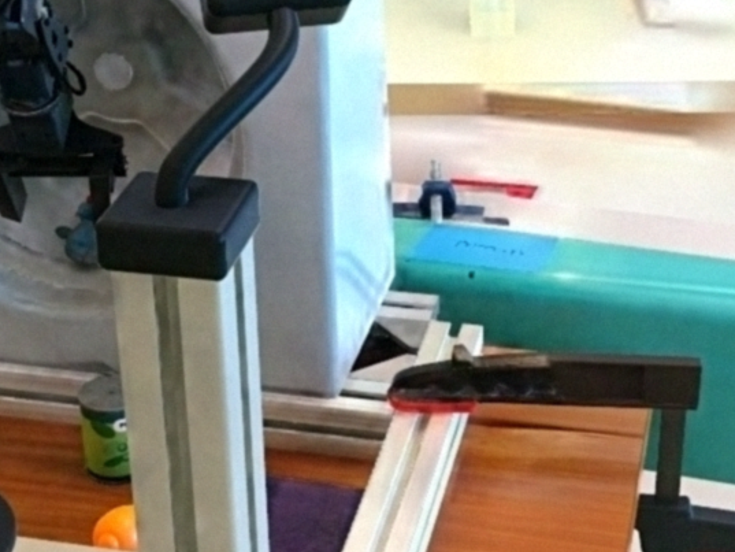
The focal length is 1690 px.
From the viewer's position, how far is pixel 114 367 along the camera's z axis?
1.129 metres

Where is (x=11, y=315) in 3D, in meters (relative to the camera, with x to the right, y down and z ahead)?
(-0.236, 0.026, 1.129)

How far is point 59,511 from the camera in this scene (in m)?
1.066

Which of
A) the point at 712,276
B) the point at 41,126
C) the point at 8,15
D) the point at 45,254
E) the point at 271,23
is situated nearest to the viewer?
the point at 271,23

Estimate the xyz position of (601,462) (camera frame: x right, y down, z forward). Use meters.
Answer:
(0.152, 0.121, 1.103)

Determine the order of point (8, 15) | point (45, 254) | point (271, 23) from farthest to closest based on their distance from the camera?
1. point (45, 254)
2. point (8, 15)
3. point (271, 23)

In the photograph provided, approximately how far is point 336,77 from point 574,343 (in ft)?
1.063

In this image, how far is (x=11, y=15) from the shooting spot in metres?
0.937

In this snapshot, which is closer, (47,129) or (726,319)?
(47,129)

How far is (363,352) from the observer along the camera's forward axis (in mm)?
1190

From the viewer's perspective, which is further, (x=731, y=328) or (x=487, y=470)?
(x=731, y=328)

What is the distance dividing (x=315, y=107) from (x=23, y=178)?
0.928 ft

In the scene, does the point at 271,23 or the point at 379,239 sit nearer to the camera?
the point at 271,23

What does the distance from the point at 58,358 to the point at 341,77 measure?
11.07 inches

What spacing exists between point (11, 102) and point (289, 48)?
0.476 meters

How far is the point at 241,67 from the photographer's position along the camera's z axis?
1.003m

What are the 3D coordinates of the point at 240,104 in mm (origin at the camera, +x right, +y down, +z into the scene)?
(-42, -57, 560)

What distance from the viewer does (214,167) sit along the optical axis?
3.676 ft

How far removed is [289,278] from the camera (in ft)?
3.494

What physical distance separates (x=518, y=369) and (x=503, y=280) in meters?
0.159

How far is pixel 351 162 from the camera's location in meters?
1.074

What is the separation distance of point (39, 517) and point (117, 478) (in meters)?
0.056

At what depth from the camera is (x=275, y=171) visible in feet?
3.382
